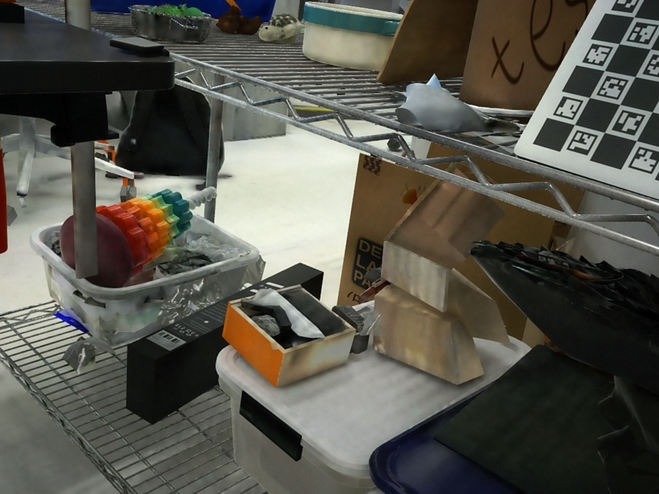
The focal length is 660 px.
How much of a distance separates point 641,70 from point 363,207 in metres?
1.165

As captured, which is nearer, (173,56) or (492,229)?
(173,56)

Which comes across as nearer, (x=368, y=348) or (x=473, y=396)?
(x=473, y=396)

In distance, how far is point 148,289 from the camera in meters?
1.156

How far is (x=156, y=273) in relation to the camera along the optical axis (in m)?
1.213

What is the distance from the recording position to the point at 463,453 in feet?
2.434

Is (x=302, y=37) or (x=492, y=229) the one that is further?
(x=492, y=229)

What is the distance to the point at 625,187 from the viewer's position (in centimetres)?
38.8

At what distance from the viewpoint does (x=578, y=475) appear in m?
0.721

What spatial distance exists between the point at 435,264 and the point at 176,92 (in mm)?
1879

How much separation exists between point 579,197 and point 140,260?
100.0 centimetres

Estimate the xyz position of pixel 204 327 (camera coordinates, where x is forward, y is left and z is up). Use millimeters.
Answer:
(1089, 205, -133)

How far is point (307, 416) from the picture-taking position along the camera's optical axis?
0.826 m

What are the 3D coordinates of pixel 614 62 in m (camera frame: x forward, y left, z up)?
(0.419, -0.181, 0.118)

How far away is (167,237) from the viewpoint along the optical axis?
126.4 centimetres

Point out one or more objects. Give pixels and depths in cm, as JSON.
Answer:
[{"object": "silver pan", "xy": [181, 30], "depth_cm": 75.0}, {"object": "brown angular block", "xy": [442, 323], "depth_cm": 91.7}, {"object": "crumpled pale blue cloth", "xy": [432, 103], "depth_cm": 45.5}]

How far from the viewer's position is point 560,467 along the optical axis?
2.398 ft

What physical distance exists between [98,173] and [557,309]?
2249mm
